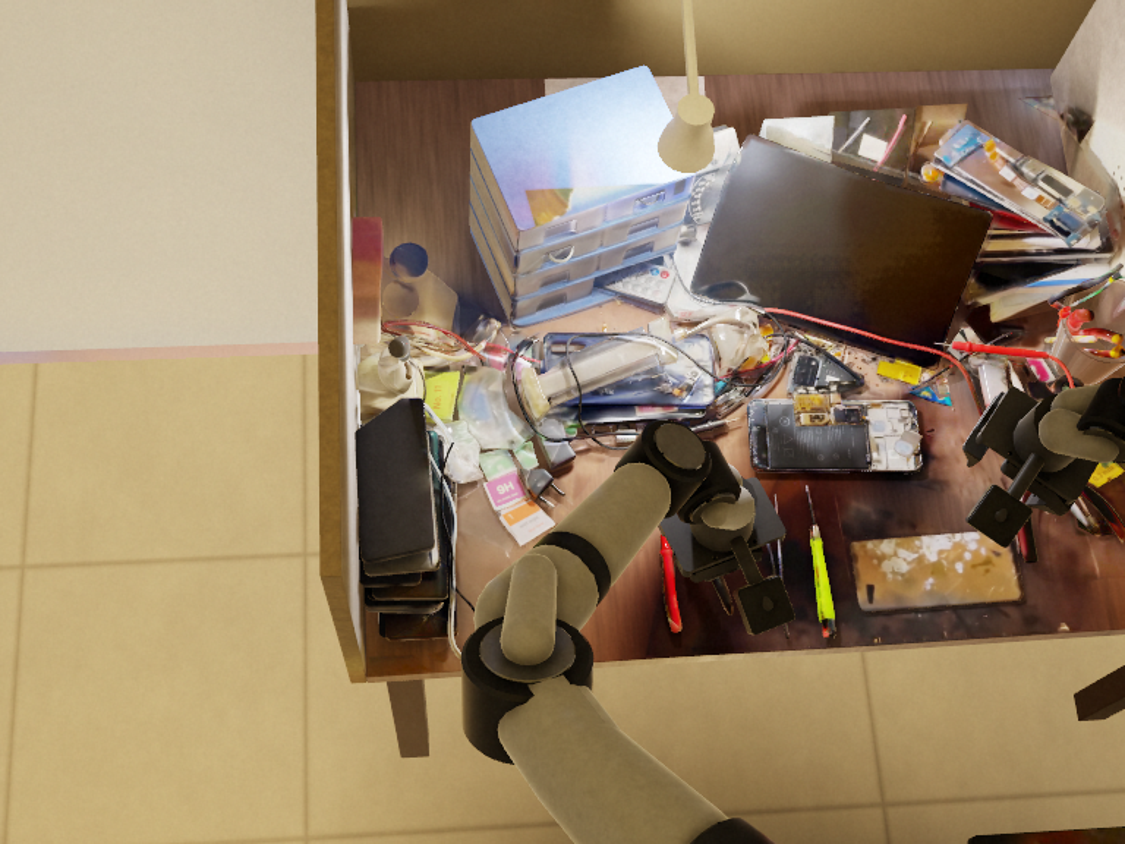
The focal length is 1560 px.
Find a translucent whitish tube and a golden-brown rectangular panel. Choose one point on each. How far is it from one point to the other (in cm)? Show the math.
Translucent whitish tube: pixel (614, 356), depth: about 154.3 cm
Golden-brown rectangular panel: pixel (942, 564), depth: about 154.8 cm
Difference in the image plane: about 38.7 cm
Depth difference = 154.8 - 154.3 = 0.5 cm
Total distance = sqrt(difference in the image plane^2 + depth difference^2) = sqrt(38.7^2 + 0.5^2) = 38.7 cm
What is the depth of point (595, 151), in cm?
146.1
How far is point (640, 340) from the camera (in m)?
1.544
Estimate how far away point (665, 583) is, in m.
1.513
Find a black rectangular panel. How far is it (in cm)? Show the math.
Pixel: (777, 251)
Opposite edges: (714, 210), (963, 292)
Apparent size = sqrt((963 - 714)^2 + (292 - 210)^2) = 262 px
Physical size: about 27.0 cm
Distance = focal length * physical size / apparent size = 1560 * 27.0 / 262 = 160.8 cm
